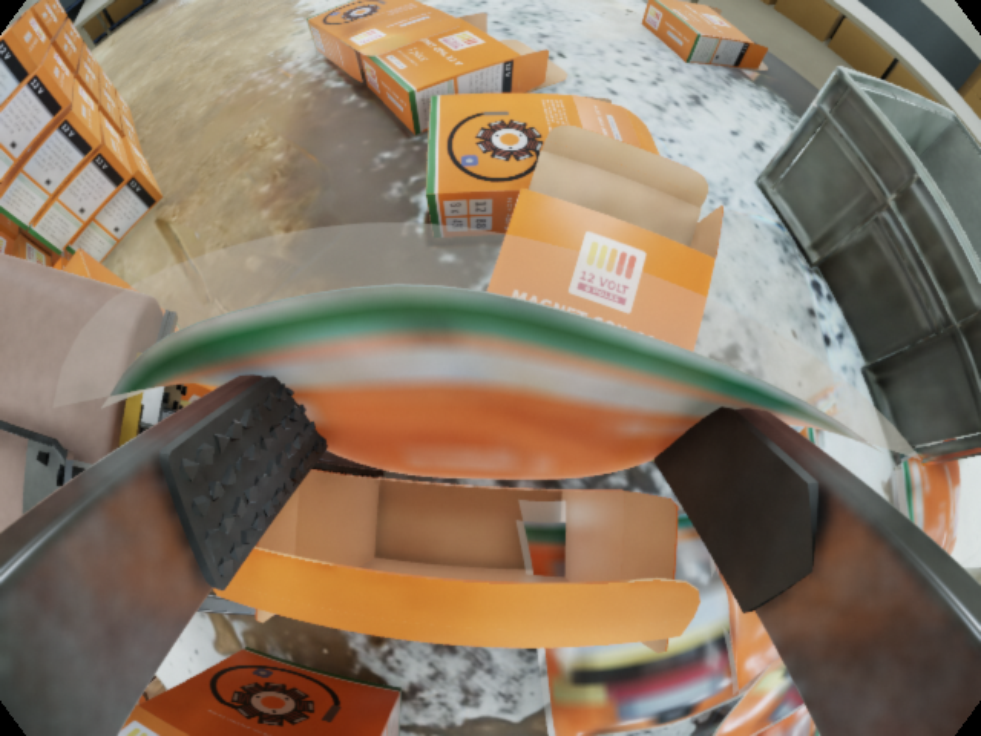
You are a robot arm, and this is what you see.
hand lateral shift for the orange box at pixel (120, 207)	14 in to the left
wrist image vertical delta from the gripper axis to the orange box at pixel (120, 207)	4 in up
